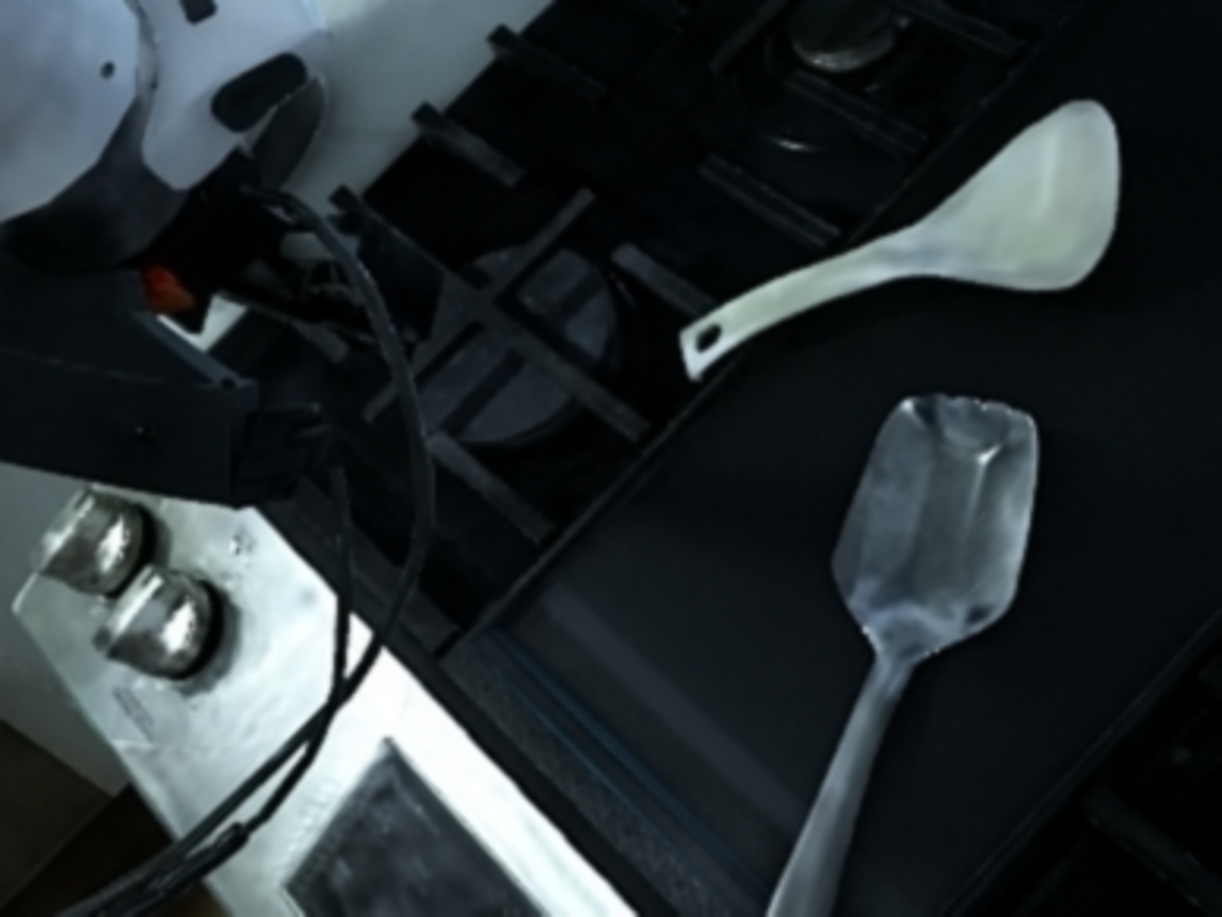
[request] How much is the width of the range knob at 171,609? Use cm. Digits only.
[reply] 4.4
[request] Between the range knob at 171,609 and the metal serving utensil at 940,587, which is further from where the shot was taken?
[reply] range knob
